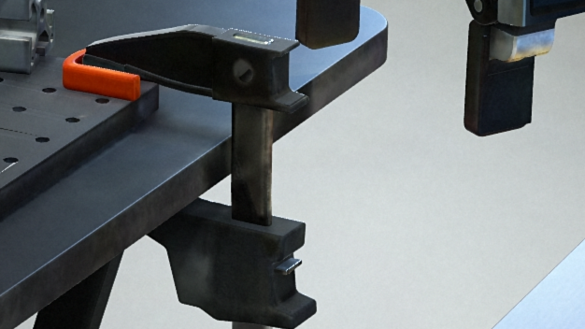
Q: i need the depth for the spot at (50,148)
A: around 1.39 meters
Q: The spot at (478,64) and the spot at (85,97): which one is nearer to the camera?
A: the spot at (478,64)
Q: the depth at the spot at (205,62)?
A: around 1.43 meters
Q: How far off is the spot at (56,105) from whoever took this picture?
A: around 1.44 meters
